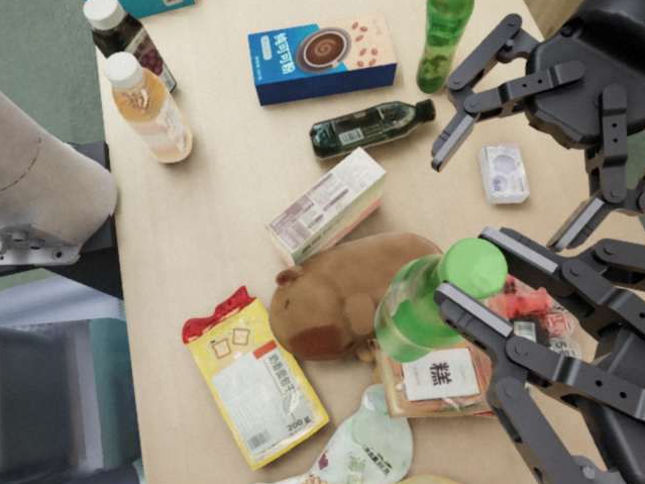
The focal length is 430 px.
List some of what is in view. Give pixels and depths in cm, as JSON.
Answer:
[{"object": "yellow snack bag", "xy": [278, 415], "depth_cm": 47.3}, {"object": "dark bottle", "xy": [390, 118], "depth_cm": 57.6}, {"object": "small box", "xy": [510, 169], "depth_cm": 58.2}]

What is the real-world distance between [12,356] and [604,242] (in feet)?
2.245

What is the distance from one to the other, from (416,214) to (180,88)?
0.416 meters

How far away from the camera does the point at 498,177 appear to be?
579 mm

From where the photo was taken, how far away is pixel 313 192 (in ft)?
1.644

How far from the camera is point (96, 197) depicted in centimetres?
56.9

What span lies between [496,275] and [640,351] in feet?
0.210

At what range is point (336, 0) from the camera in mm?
720

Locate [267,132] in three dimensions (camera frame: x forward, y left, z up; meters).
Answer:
(0.642, 0.082, 0.163)

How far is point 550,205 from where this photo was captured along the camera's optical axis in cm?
58.7

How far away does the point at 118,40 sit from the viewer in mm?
537

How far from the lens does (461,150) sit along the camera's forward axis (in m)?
0.620

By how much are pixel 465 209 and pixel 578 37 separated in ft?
1.103

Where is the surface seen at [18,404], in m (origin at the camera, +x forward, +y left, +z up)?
(0.557, 0.404, -0.216)

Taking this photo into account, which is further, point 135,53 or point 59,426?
point 59,426

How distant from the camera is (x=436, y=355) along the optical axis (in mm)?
444

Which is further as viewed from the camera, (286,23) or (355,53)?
(286,23)

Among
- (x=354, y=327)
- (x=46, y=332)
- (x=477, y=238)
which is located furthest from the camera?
(x=46, y=332)
